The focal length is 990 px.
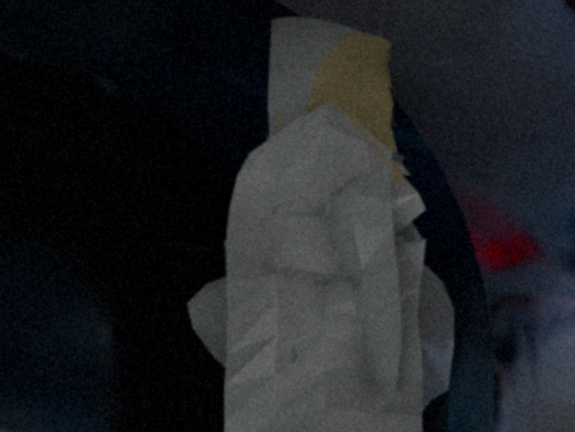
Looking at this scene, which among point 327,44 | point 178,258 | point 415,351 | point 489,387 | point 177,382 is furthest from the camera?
point 178,258

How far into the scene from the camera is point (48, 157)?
27.8cm

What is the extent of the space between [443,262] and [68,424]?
0.108 metres

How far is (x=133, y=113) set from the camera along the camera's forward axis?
0.879 feet

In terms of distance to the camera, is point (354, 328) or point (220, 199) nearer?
point (354, 328)

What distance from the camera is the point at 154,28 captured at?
248mm

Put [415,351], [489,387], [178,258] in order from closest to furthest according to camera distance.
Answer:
1. [415,351]
2. [489,387]
3. [178,258]

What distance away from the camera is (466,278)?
0.187m

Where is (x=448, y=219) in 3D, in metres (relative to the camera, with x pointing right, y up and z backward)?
(0.032, -0.001, -0.195)

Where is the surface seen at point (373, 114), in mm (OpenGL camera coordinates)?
(11, 13, -125)

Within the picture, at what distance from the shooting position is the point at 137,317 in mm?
259

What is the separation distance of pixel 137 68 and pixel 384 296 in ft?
0.602

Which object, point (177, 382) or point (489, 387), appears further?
point (177, 382)

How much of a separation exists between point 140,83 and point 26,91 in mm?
33

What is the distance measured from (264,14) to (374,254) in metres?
0.149

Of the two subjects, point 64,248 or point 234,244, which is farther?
point 64,248

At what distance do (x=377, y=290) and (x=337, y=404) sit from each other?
0.036 ft

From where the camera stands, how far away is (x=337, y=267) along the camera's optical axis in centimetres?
9.3

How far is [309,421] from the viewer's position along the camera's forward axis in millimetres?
84

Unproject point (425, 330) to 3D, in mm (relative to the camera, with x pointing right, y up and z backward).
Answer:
(15, -12, -106)

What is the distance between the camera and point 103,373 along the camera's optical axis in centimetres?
25.1

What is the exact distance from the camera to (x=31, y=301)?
0.264 m
